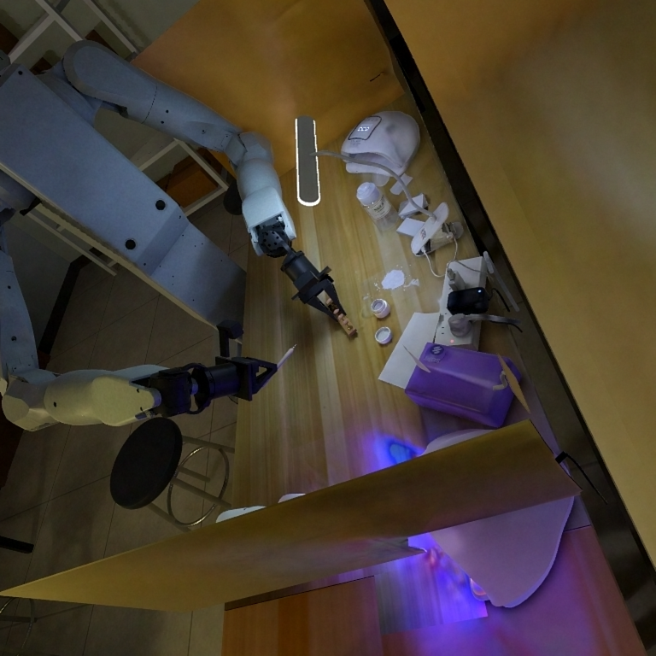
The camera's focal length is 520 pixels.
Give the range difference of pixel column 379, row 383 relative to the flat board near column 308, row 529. From the viewpoint, pixel column 379, row 383 is farther than the flat board near column 308, row 529 by approximately 0.371 m.
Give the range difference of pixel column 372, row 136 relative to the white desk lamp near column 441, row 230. From the viewpoint, pixel column 372, row 136 is farther than the white desk lamp near column 441, row 230 by approximately 0.234 m.
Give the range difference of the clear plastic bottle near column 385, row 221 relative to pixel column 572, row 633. From the viewpoint, the clear plastic bottle near column 385, row 221 is farther than pixel column 572, row 633 by approximately 0.555 m.
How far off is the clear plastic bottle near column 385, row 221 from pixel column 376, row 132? In the real scene, pixel column 376, row 132 and the clear plastic bottle near column 385, row 221 are separated by 0.258 m, point to point.
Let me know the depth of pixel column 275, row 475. As far as I can tell, pixel column 275, row 475 is 1.010 m from the camera.
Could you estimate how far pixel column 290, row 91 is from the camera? The scene depth at pixel column 290, row 91 is 1.449 m.
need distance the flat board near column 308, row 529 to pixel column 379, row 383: A string stretched from the flat board near column 308, row 529 to pixel column 379, row 383 would measure 0.412 m.
